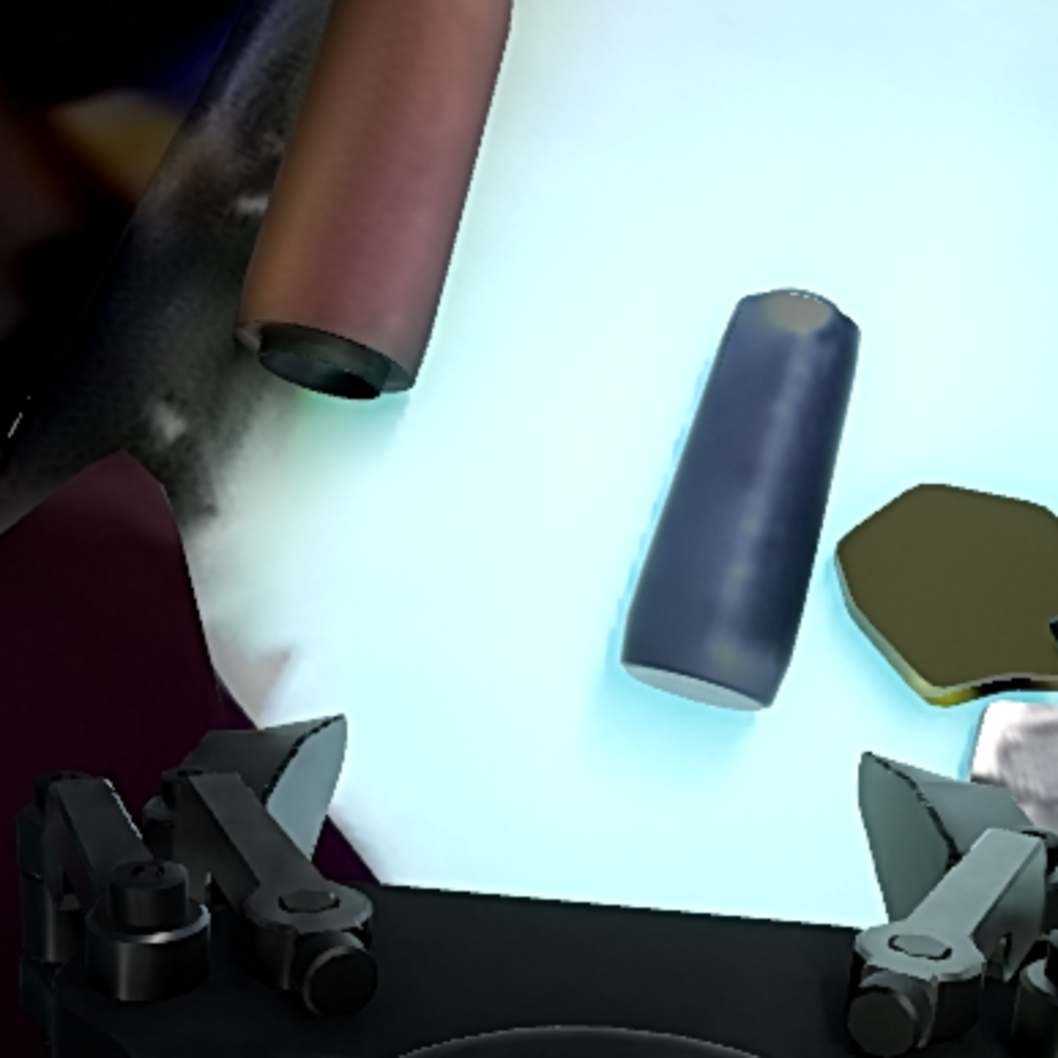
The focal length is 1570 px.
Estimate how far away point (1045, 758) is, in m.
0.412
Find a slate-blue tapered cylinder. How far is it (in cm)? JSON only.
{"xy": [761, 529], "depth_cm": 38.5}
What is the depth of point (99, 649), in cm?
39.2
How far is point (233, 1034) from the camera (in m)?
0.122
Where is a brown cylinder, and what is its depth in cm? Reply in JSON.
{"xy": [373, 310], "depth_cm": 38.2}
